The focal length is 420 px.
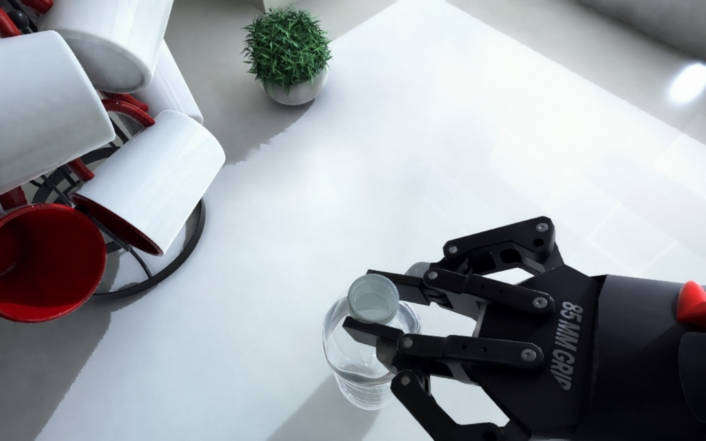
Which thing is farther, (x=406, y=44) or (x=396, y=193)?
(x=406, y=44)

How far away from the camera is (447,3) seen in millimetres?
760

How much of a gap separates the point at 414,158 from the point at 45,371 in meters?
0.478

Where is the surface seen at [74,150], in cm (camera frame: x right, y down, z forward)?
(-17.3, -4.3, 26.1)

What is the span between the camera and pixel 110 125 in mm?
266

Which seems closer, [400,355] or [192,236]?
[400,355]

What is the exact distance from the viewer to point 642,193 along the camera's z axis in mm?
523

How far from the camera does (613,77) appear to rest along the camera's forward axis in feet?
2.106

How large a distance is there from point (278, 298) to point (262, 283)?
0.027m

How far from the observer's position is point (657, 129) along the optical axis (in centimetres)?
58.2

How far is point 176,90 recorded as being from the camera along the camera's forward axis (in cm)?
43.0

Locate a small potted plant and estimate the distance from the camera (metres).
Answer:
[280, 51], 0.539 metres

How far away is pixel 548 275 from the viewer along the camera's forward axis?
0.678ft

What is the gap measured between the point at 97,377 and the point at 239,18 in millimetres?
617

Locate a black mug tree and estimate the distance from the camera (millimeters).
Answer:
[118, 294], 454 millimeters

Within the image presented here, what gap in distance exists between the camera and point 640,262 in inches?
18.60

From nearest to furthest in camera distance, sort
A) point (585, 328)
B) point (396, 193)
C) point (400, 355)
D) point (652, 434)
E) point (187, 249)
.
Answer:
point (652, 434) < point (585, 328) < point (400, 355) < point (187, 249) < point (396, 193)

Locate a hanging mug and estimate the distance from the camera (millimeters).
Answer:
(129,182), 336 millimeters

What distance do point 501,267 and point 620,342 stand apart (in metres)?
0.093

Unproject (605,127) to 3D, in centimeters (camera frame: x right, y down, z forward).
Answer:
(35.2, -13.0, 58.6)
